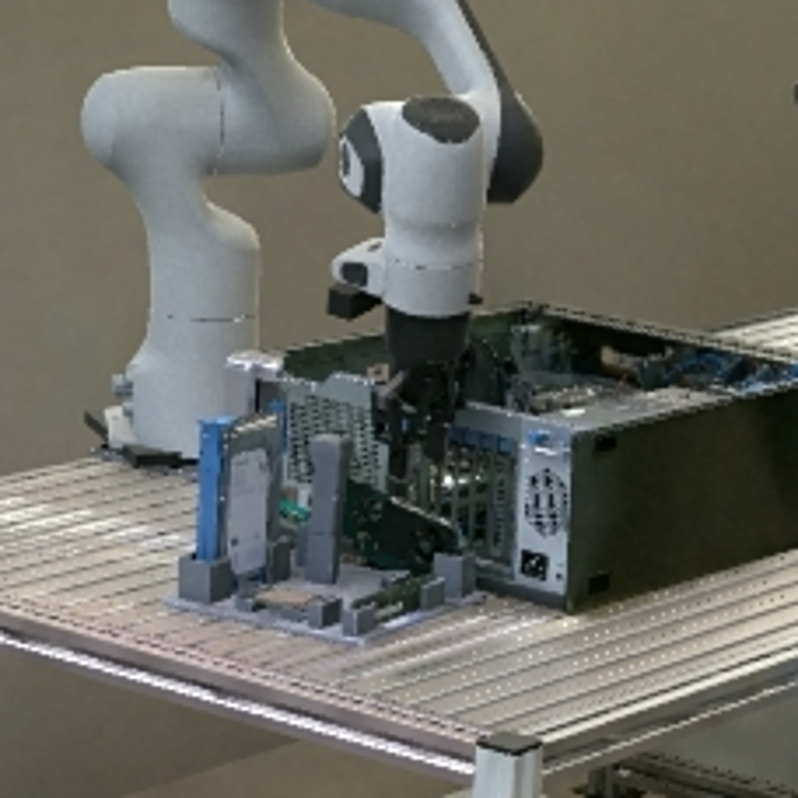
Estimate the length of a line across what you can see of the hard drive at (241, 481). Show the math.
Real span ≈ 15.0 cm
Edges: (241, 416), (241, 581)
Span in pixels = 581 − 416 = 165 px
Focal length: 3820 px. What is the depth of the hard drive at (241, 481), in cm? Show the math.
Depth = focal length × real span ÷ span in pixels = 3820 × 15.0 ÷ 165 = 347.3 cm
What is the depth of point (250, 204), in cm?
492.9
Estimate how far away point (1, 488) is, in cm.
378.1
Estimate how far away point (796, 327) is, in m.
4.845
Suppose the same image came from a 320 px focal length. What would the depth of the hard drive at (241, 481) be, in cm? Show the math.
Depth = focal length × real span ÷ span in pixels = 320 × 15.0 ÷ 165 = 29.1 cm
